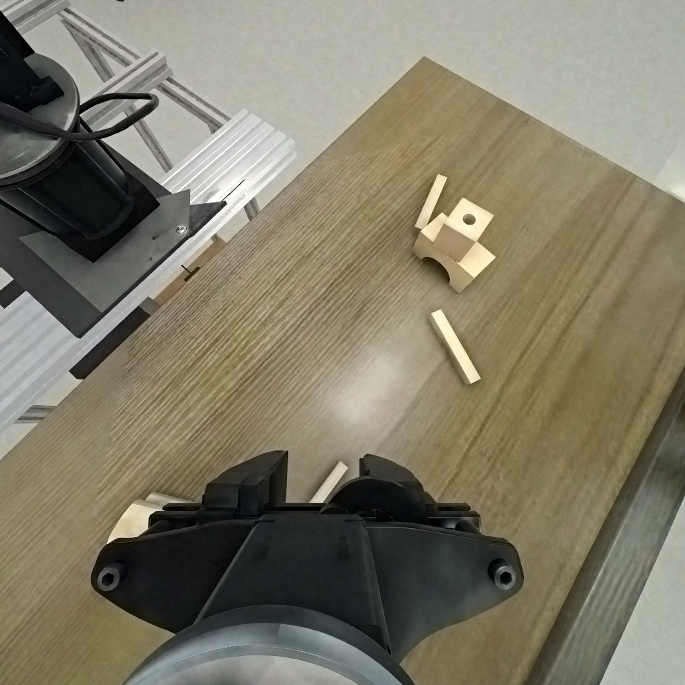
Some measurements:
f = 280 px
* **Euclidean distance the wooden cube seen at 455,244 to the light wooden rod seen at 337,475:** 0.206 m
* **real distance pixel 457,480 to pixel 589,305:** 0.208 m
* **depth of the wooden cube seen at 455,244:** 0.227 m
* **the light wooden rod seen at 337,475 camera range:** 0.216 m
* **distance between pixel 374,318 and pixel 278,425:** 0.127 m
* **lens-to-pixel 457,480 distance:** 0.225 m
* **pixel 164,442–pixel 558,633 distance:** 0.334 m
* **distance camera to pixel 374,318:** 0.260 m
